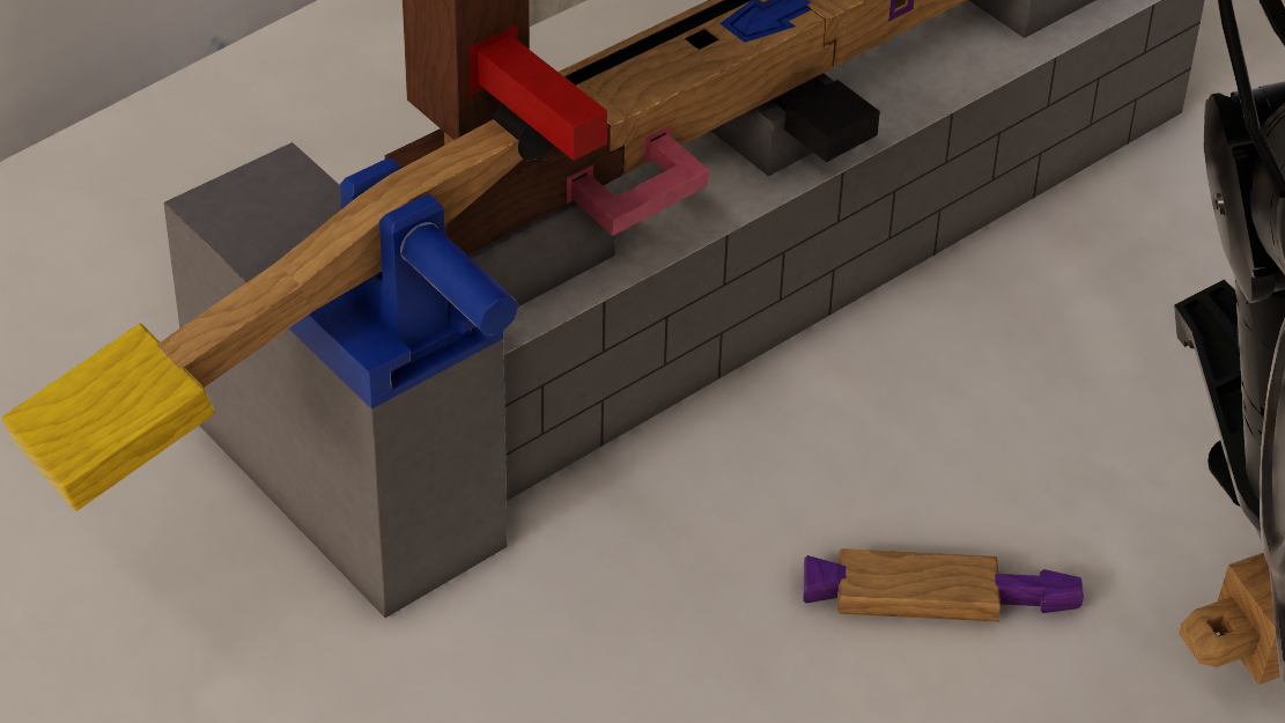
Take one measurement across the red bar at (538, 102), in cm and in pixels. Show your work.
Actual span ≈ 1.9 cm
Edges: (524, 120), (561, 74)
Span in the image = √((561 - 524)² + (120 - 74)²) = 59 px
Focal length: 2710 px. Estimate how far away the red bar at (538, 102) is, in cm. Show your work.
Distance from the camera = focal length · actual span / span in the image = 2710 · 1.9 / 59 = 87.3 cm
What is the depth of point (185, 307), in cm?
97.7
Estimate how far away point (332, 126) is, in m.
1.15
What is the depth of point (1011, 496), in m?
1.01
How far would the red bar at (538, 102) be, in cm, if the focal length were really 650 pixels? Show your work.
Distance from the camera = focal length · actual span / span in the image = 650 · 1.9 / 59 = 20.9 cm
